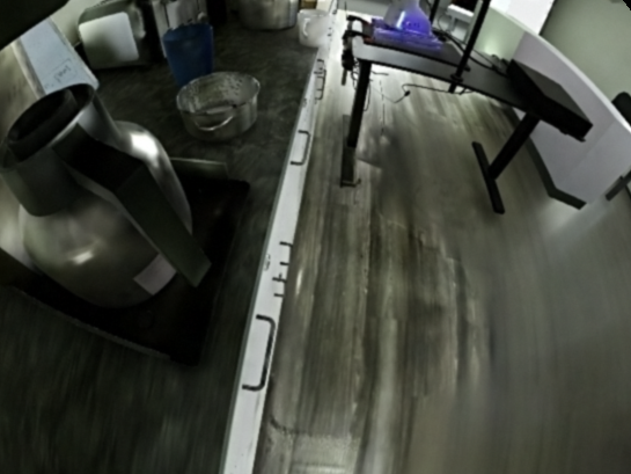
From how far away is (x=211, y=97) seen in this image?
1.291 ft

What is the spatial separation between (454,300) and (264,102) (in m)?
1.158

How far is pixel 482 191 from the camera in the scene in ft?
5.081

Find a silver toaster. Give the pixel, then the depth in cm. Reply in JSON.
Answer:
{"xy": [112, 22], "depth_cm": 36.0}

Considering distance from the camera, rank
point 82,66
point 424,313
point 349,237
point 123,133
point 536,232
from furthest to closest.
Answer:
point 536,232 → point 349,237 → point 424,313 → point 82,66 → point 123,133

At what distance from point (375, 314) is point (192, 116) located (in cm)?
100.1

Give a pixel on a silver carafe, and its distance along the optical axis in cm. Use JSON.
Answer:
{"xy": [83, 159], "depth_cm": 11.5}

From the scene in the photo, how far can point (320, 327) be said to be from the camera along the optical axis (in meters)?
1.050

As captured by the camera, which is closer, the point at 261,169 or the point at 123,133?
the point at 123,133

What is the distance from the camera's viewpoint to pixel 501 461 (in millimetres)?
778

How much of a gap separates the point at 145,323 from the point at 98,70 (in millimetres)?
733

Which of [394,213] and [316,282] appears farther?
[394,213]

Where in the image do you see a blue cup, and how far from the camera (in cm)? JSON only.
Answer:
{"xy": [189, 60], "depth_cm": 34.8}

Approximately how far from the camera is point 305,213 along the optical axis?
51.48 inches

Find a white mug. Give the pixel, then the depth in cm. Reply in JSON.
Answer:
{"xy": [312, 17], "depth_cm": 49.3}

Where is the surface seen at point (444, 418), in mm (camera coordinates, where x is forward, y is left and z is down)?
(893, -538, 733)

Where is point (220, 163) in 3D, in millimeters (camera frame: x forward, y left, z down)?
(289, 104, -81)

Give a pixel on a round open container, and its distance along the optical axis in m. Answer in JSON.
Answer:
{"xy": [232, 86], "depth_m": 0.385}

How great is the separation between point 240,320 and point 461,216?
4.867 ft

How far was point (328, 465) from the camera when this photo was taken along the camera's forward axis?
78.0cm

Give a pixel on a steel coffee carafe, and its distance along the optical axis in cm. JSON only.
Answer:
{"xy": [256, 2], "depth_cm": 52.5}

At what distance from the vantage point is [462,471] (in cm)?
76.9

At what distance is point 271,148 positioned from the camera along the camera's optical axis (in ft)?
1.191
